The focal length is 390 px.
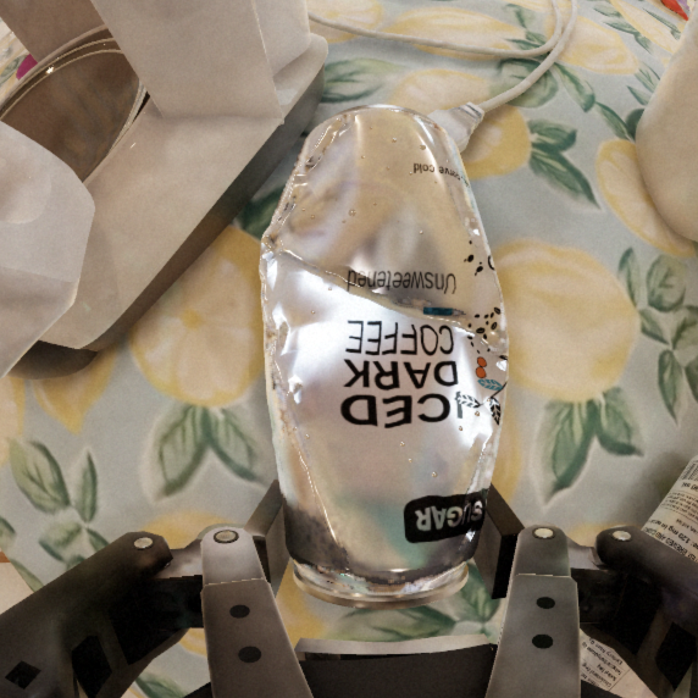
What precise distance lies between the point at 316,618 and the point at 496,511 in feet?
0.296

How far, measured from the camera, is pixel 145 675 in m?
0.123

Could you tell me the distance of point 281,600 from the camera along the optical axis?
0.131 meters

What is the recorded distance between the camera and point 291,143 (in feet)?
0.534

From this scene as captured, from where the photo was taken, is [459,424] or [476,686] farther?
[459,424]

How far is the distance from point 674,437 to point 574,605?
149 millimetres

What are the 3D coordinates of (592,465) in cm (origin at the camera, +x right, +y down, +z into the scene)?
(10.1, 4.8, 13.5)

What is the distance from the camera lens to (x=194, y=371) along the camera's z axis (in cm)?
15.0

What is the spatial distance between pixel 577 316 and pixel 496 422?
0.079 m

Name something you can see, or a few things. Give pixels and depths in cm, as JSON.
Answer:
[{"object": "silver can", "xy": [389, 417], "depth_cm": 10.1}]

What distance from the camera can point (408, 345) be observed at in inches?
4.40

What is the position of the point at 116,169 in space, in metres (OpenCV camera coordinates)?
(-0.081, -0.063, 0.109)

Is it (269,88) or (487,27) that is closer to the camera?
(269,88)

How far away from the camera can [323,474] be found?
9.1 cm

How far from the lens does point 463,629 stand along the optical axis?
12.5cm

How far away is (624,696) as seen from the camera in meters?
0.071

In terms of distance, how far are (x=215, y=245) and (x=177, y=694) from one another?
214 millimetres

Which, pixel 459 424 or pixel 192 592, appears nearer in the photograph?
pixel 192 592
